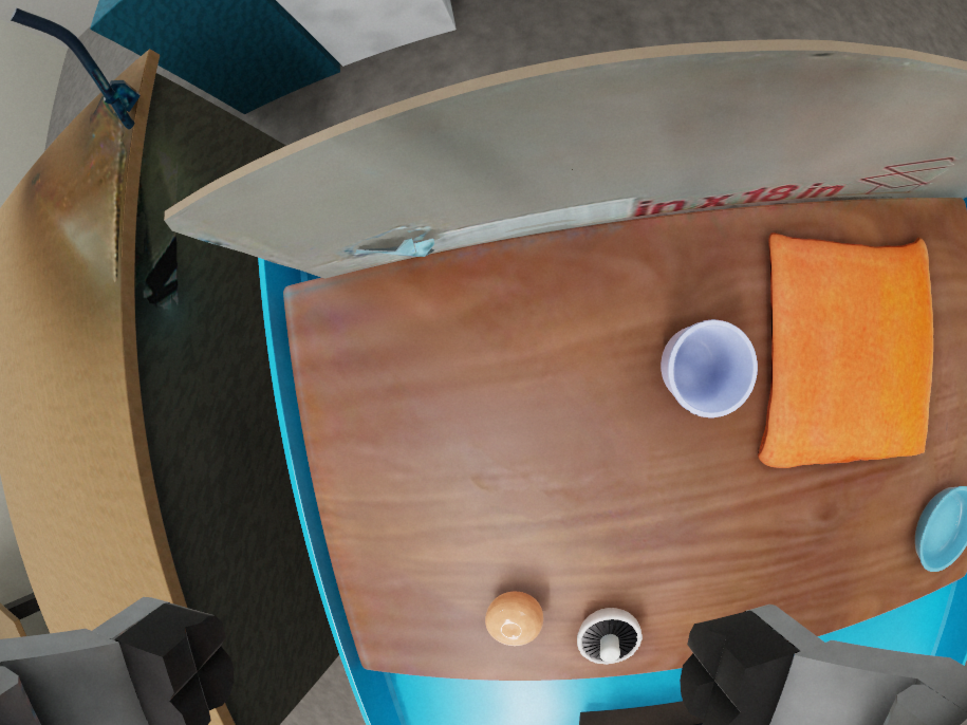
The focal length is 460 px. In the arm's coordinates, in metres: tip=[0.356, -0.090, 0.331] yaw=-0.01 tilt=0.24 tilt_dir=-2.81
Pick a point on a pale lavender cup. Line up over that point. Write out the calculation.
Pale lavender cup: at (714, 349)
Spot straight below the gripper: (550, 417)
Error right in the picture: about 0.104 m
Error up in the picture: about 0.045 m
Picture right, in the arm's axes = (cos(yaw), sin(yaw)) = (cos(-0.01), sin(-0.01)) = (1.000, -0.010)
Picture up, in the arm's axes = (-sin(yaw), cos(yaw)) = (0.010, 1.000)
Move = error right * picture right + error up * picture up = 0.104 * (1.000, -0.010) + 0.045 * (0.010, 1.000) = (0.104, 0.044) m
Target = tip + move = (0.356, -0.090) + (0.104, 0.044) = (0.460, -0.046) m
Length of the move = sqrt(0.104^2 + 0.044^2) = 0.113 m
Already lined up (within 0.02 m)? 0.113 >= 0.02, so no
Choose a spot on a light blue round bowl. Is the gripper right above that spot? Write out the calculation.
Light blue round bowl: at (942, 534)
Spot straight below the gripper: (550, 417)
Error right in the picture: about 0.345 m
Error up in the picture: about -0.103 m
Picture right, in the arm's axes = (cos(yaw), sin(yaw)) = (cos(-0.01), sin(-0.01)) = (1.000, -0.010)
Picture up, in the arm's axes = (-sin(yaw), cos(yaw)) = (0.010, 1.000)
Move = error right * picture right + error up * picture up = 0.345 * (1.000, -0.010) + (-0.103) * (0.010, 1.000) = (0.344, -0.106) m
Target = tip + move = (0.356, -0.090) + (0.344, -0.106) = (0.700, -0.196) m
Length of the move = sqrt(0.344^2 + (-0.106)^2) = 0.360 m
Lined up (within 0.02 m)? 0.360 >= 0.02, so no
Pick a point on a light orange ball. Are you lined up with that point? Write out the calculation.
Light orange ball: at (502, 615)
Spot straight below the gripper: (550, 417)
Error right in the picture: about -0.023 m
Error up in the picture: about -0.131 m
Picture right, in the arm's axes = (cos(yaw), sin(yaw)) = (cos(-0.01), sin(-0.01)) = (1.000, -0.010)
Picture up, in the arm's axes = (-sin(yaw), cos(yaw)) = (0.010, 1.000)
Move = error right * picture right + error up * picture up = -0.023 * (1.000, -0.010) + (-0.131) * (0.010, 1.000) = (-0.024, -0.131) m
Target = tip + move = (0.356, -0.090) + (-0.024, -0.131) = (0.332, -0.221) m
Length of the move = sqrt((-0.024)^2 + (-0.131)^2) = 0.133 m
Lined up (within 0.02 m)? 0.133 >= 0.02, so no
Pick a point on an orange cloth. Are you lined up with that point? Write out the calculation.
Orange cloth: at (836, 329)
Spot straight below the gripper: (550, 417)
Error right in the picture: about 0.193 m
Error up in the picture: about 0.060 m
Picture right, in the arm's axes = (cos(yaw), sin(yaw)) = (cos(-0.01), sin(-0.01)) = (1.000, -0.010)
Picture up, in the arm's axes = (-sin(yaw), cos(yaw)) = (0.010, 1.000)
Move = error right * picture right + error up * picture up = 0.193 * (1.000, -0.010) + 0.060 * (0.010, 1.000) = (0.194, 0.058) m
Target = tip + move = (0.356, -0.090) + (0.194, 0.058) = (0.550, -0.032) m
Length of the move = sqrt(0.194^2 + 0.058^2) = 0.202 m
Lined up (within 0.02 m)? 0.202 >= 0.02, so no
